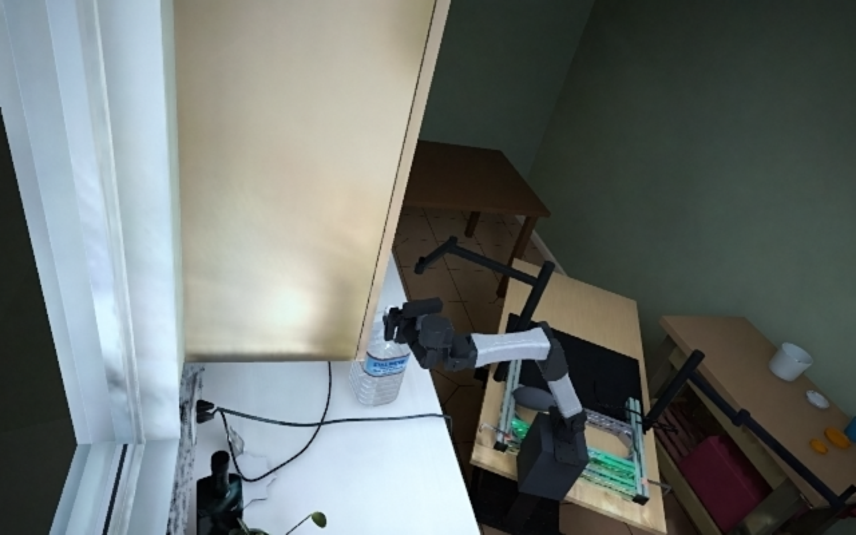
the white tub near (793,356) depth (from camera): 2.26 metres
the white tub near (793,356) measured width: 0.17 metres
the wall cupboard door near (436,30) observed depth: 0.67 metres
